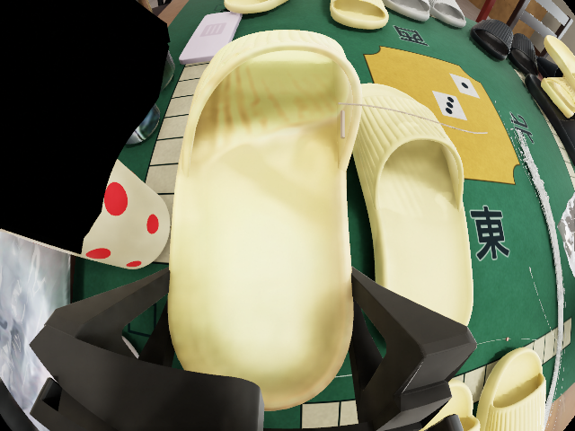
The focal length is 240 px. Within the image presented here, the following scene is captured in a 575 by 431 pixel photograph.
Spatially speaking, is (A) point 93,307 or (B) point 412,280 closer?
(A) point 93,307

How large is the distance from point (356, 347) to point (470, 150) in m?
0.264

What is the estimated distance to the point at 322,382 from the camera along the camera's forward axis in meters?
0.087

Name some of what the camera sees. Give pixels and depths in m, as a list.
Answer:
- lilac rectangular slab (204, 38): 0.274 m
- yellow slipper (249, 129): 0.137 m

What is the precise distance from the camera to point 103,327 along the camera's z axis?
5.4 centimetres

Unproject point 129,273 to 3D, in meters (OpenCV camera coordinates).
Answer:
(-0.142, 0.052, 0.181)

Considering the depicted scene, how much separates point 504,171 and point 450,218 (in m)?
0.148

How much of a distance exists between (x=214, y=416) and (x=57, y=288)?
0.654 ft

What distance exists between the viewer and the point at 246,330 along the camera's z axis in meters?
0.104

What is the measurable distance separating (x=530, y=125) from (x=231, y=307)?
0.515 meters

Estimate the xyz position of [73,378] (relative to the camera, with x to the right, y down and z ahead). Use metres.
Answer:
(-0.054, 0.041, 0.033)

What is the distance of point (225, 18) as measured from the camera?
29.4 centimetres

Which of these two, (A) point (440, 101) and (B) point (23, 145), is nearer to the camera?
(B) point (23, 145)

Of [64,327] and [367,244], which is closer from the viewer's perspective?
[64,327]

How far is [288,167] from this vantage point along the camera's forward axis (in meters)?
0.126

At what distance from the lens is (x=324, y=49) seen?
7.9 centimetres

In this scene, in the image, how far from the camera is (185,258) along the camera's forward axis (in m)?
0.108

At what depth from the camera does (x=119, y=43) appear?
0.039 feet
